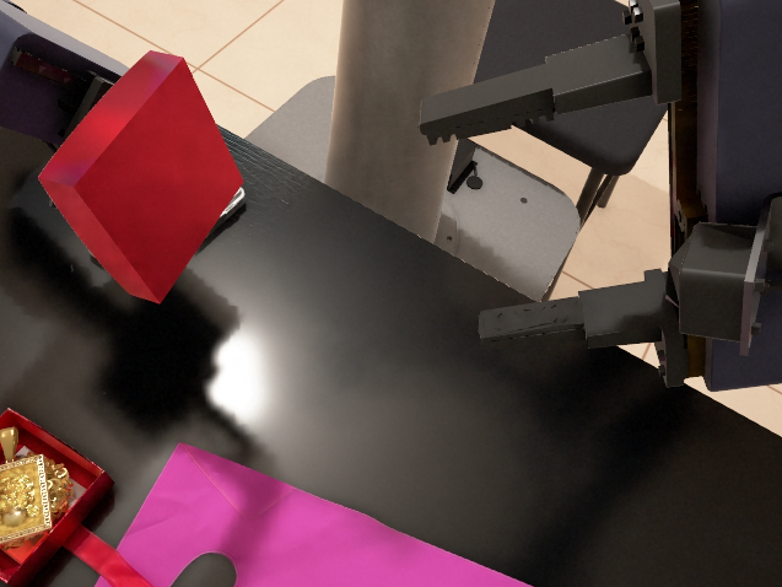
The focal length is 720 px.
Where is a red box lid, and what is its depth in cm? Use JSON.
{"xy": [135, 165], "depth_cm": 29.6}
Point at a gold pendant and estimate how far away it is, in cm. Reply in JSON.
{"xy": [7, 511], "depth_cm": 42.9}
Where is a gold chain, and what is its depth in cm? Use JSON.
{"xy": [55, 478], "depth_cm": 44.7}
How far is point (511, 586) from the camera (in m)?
0.466
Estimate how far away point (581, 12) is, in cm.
128.7
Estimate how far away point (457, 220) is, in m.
1.162
